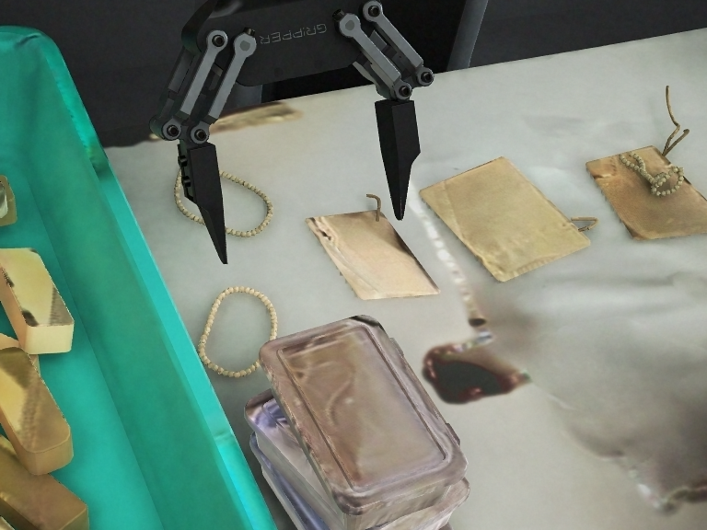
[request] How far back from the lens is the spot at pixel 34,60? Reply in plain English.
[reply] 0.876 m.
[request] Along the viewing direction, how far away is the cream bead necklace at pixel 261,297? Reply in plain English.
[reply] 0.852 m or so.
[request] Quick one: the tan pouch at pixel 686,218 nearer the lens than the gold-brown block at pixel 35,410?
[reply] no
[request] In this picture, how far from the camera is the beige bead necklace at pixel 656,182? Reply in plain English.
[reply] Somewhere near 0.947 m.
[request] the spot at pixel 526,39 further than 1 m from cam
[reply] yes
[request] How distant is the spot at pixel 526,39 from the beige bead necklace at pixel 656,182? Reply in plain English.
[reply] About 1.423 m apart.
[request] Depth of the spot at pixel 117,514 from the viewer? Reply in plain English.
[reply] The camera is 0.727 m from the spot at pixel 117,514.
